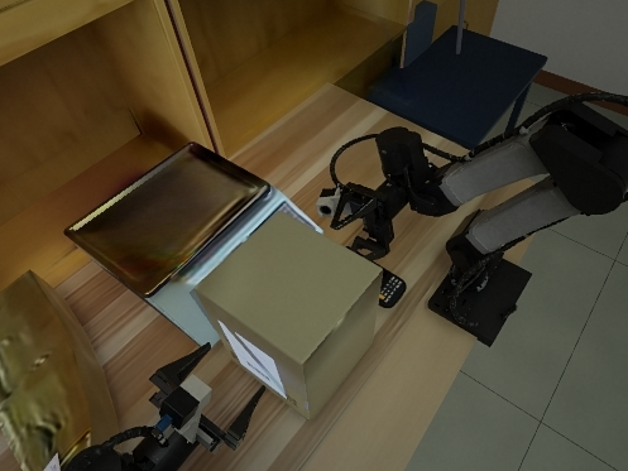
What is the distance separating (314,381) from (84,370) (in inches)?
14.52

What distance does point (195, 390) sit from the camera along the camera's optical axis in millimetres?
473

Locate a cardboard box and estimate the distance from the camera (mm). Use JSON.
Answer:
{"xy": [308, 323], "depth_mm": 545}

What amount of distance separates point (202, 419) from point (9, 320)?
15.98 inches

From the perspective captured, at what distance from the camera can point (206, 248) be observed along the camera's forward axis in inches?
31.59

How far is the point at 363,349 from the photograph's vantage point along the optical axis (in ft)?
2.426

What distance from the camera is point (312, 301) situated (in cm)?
56.5

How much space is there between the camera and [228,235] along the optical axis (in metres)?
0.825

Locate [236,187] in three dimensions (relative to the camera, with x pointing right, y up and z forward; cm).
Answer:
(-15.2, 9.5, 88.2)

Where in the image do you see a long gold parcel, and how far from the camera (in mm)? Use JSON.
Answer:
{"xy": [29, 363], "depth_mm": 694}

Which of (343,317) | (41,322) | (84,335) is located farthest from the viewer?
(84,335)

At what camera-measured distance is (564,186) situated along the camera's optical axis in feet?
1.677

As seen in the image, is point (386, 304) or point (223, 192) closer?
point (386, 304)

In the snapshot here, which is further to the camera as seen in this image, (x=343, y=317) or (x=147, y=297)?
(x=147, y=297)

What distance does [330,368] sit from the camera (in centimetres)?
62.4

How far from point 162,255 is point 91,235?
14.6 centimetres

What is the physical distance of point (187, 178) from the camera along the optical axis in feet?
2.969

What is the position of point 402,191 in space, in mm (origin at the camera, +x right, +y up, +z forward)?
(150, 75, 731)

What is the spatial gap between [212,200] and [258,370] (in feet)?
1.158
